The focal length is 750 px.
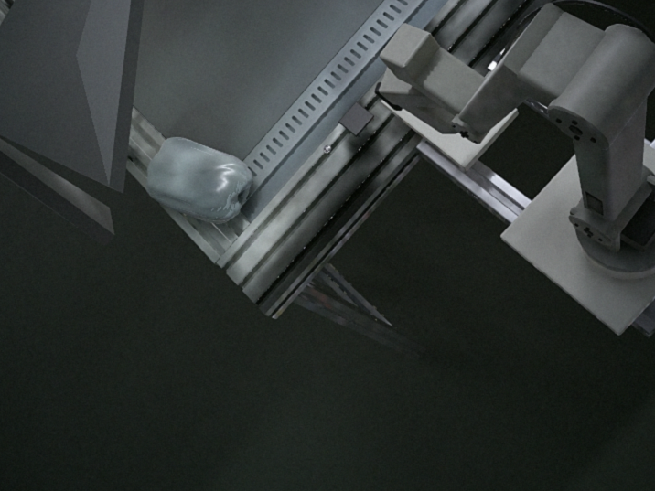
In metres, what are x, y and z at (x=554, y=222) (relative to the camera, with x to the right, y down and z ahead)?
(0.197, -0.020, 0.646)

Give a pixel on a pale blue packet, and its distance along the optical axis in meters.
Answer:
(222, 177), 0.813 meters

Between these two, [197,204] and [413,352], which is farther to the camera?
[413,352]

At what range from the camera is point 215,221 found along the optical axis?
0.830 metres

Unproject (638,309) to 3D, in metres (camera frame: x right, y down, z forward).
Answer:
(0.252, 0.052, 0.604)

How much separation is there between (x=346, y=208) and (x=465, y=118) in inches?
10.68

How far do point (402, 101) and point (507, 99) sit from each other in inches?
7.70

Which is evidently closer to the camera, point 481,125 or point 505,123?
point 481,125

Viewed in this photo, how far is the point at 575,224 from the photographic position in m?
0.571

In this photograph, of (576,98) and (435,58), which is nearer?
(576,98)

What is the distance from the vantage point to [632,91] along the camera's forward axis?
0.373 m

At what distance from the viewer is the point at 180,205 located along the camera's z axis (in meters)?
0.833

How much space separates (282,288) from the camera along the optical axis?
2.613 ft

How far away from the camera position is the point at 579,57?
1.267ft

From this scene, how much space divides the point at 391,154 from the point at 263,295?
8.12 inches

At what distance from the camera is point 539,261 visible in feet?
2.110

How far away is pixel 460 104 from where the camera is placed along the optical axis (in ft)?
1.855

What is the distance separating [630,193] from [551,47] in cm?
18.8
